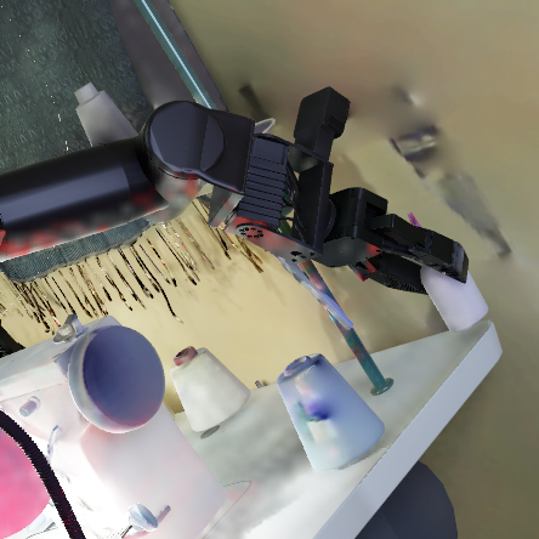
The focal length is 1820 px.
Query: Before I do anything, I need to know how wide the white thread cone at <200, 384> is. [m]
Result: Approximately 0.07 meters.
